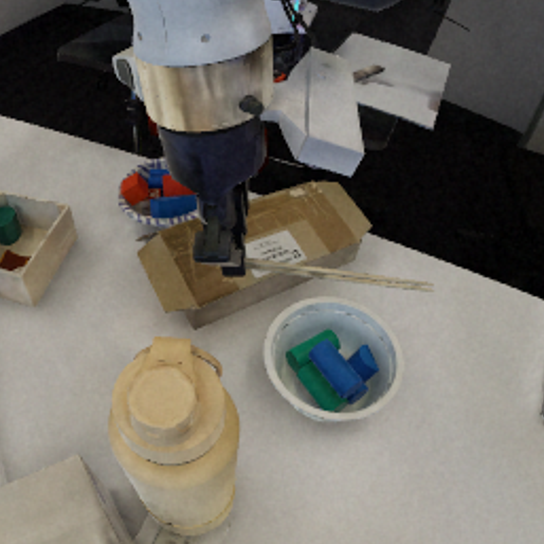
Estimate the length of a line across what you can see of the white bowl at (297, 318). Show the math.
Real span ~ 15.4 cm
Edges: (265, 358), (404, 358)
Apparent span = 404 - 265 = 139 px
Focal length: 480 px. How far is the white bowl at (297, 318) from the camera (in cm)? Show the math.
Distance = focal length * real span / apparent span = 480 * 15.4 / 139 = 53.2 cm
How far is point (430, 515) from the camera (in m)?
0.468
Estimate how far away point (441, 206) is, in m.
2.051
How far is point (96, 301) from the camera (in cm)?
56.7
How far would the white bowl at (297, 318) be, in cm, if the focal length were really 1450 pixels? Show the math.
Distance = focal length * real span / apparent span = 1450 * 15.4 / 139 = 160.6 cm
